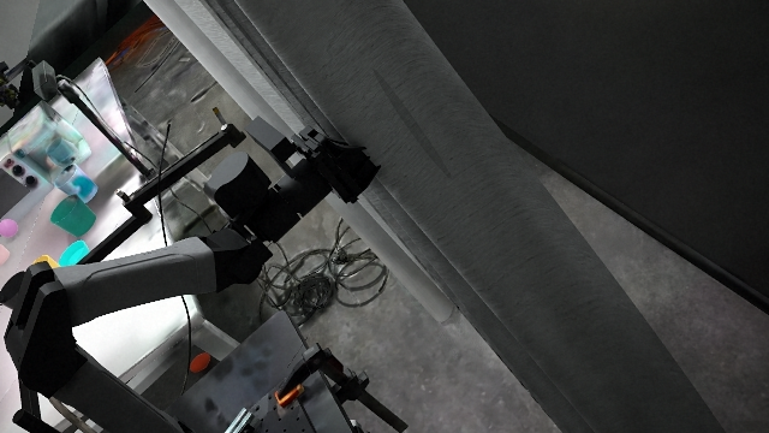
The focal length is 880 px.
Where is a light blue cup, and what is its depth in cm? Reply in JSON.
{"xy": [73, 175], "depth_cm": 289.9}
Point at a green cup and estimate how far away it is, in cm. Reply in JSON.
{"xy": [79, 214], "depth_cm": 278.8}
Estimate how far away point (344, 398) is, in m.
1.366
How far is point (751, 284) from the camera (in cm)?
225.6
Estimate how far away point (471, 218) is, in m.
1.277
